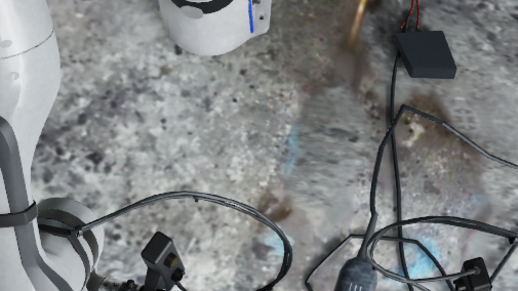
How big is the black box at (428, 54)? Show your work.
True size ≈ 7.6 cm
Edge pixels: (401, 54), (452, 54)
Size in the image = 452 − 401 = 51 px
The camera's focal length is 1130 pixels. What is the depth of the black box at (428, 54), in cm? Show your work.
Depth = focal length × true size ÷ size in the image = 1130 × 7.6 ÷ 51 = 168.4 cm
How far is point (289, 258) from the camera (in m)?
1.39
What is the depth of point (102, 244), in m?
1.30
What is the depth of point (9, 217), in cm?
114.1
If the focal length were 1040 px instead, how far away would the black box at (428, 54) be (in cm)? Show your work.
Depth = focal length × true size ÷ size in the image = 1040 × 7.6 ÷ 51 = 155.0 cm
